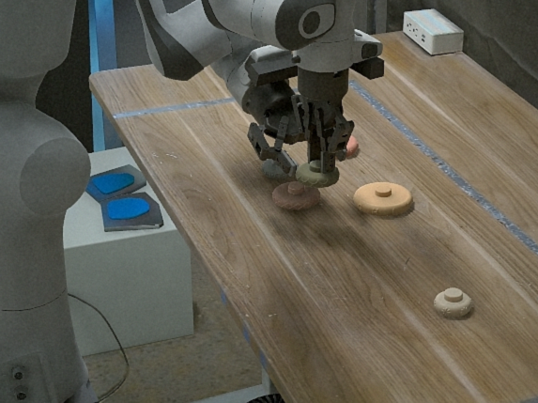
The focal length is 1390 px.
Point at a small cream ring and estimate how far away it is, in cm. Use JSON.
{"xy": [453, 299], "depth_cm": 192.5}
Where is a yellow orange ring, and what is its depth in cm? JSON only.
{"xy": [375, 197], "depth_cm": 220.0}
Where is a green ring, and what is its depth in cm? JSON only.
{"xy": [307, 176], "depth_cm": 208.3}
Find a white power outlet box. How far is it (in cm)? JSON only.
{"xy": [429, 25], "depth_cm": 280.1}
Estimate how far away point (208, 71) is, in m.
2.692
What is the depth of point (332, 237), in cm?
212.2
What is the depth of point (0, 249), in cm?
161.5
